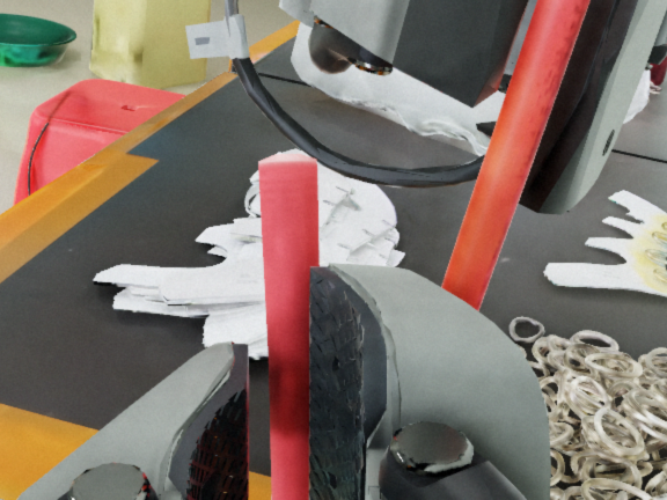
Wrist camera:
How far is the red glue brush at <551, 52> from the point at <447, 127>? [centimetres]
~60.2 centimetres.
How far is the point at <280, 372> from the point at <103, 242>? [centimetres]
~40.6 centimetres.
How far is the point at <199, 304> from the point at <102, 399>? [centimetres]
~8.7 centimetres.
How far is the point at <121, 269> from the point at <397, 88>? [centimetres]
~36.2 centimetres.
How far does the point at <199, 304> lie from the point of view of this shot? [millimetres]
~449 millimetres.
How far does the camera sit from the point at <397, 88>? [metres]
~0.750 metres.
